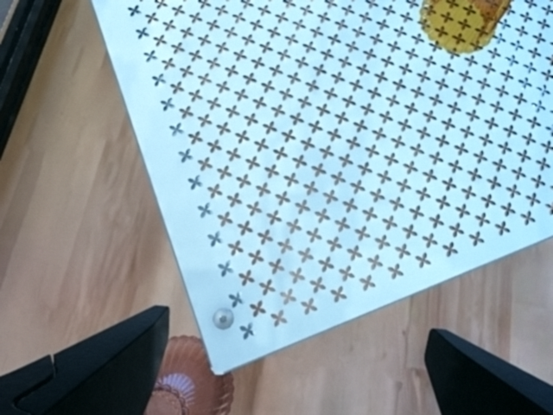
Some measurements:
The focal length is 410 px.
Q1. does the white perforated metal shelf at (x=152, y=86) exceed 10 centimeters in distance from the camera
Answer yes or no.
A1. Yes.

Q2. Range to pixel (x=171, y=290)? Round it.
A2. I'd say 29 centimeters.

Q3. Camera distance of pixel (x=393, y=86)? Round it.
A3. Roughly 19 centimeters from the viewpoint.

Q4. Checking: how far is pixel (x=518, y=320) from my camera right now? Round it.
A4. I'd estimate 30 centimeters.

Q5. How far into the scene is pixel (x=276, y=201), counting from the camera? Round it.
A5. About 17 centimeters from the camera.

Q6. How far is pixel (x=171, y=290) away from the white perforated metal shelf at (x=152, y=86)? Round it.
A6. Close to 16 centimeters.

